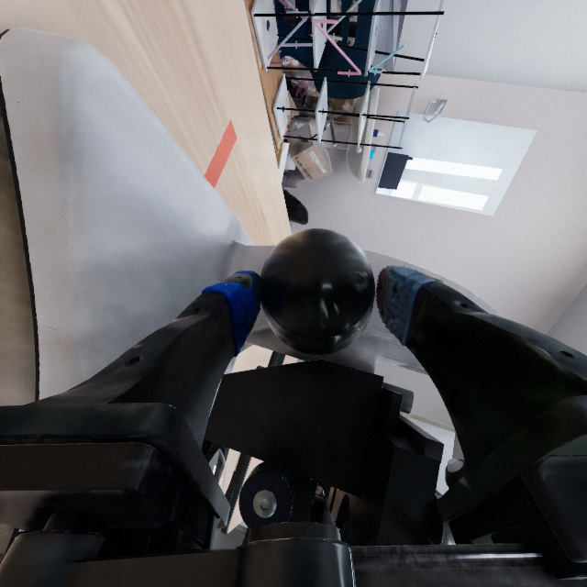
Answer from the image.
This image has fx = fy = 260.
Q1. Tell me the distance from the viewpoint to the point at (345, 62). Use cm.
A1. Around 96 centimetres.

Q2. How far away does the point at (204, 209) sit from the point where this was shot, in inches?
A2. Around 6 inches.

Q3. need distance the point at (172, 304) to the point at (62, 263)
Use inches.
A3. Around 2 inches.

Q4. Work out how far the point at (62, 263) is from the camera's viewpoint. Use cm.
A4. Around 10 centimetres.

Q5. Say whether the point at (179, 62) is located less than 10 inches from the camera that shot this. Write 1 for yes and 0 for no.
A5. 1

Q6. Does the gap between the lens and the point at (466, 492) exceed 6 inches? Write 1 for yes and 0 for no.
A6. 0

